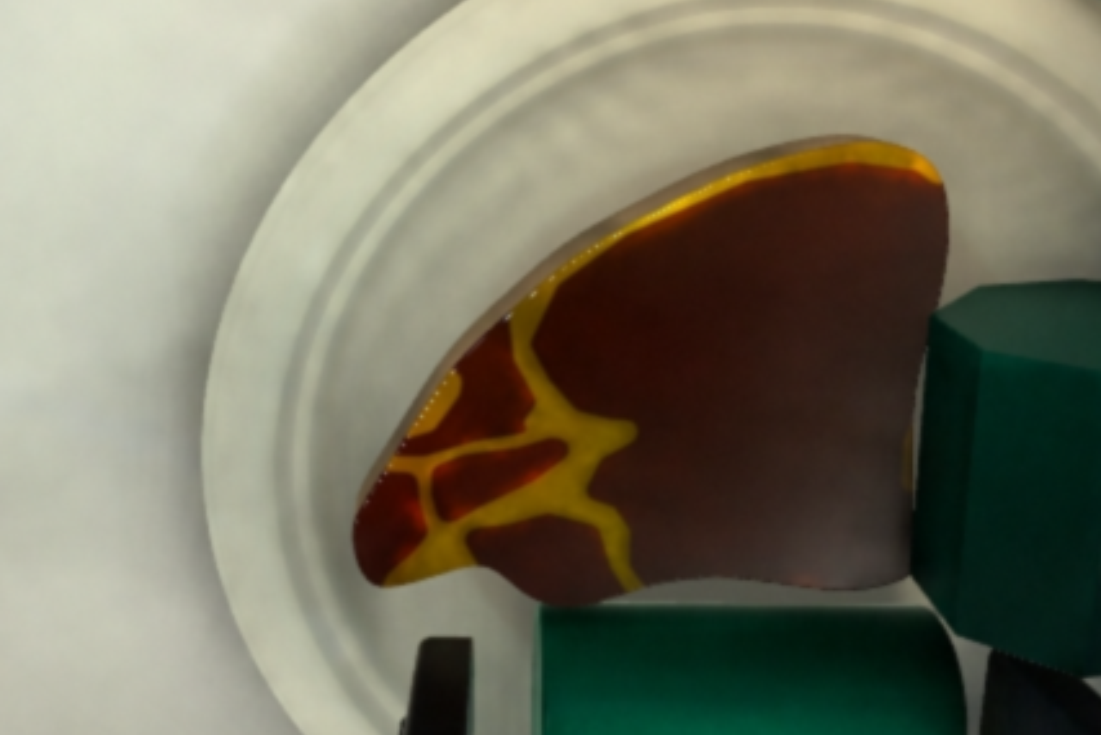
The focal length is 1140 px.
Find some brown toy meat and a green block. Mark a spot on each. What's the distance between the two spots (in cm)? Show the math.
Brown toy meat: at (692, 460), depth: about 15.9 cm
Green block: at (782, 666), depth: about 16.1 cm
Gap in the image plane: about 3.2 cm
Depth gap = 16.1 - 15.9 = 0.2 cm
Total distance = sqrt(gap in the image plane^2 + depth gap^2) = sqrt(3.2^2 + 0.2^2) = 3.2 cm
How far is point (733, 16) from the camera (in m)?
0.14
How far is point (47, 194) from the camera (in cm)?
16.1
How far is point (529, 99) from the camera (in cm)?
14.7
